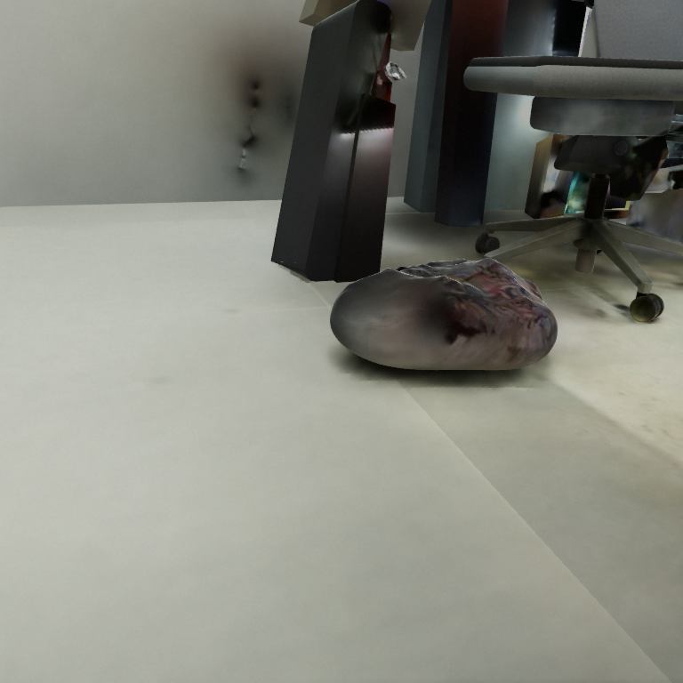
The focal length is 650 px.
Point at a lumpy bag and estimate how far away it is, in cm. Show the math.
Pixel: (418, 325)
Edges: (331, 313), (553, 313)
Size in the image = 553 − 331 = 222 px
Actual size ≈ 39.6 cm
Depth = focal length × actual size ÷ size in the image = 650 × 39.6 ÷ 222 = 115.9 cm
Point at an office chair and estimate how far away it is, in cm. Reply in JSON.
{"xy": [631, 107], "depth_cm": 151.1}
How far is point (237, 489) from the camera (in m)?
0.857
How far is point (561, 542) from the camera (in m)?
0.778
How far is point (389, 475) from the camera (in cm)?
89.9
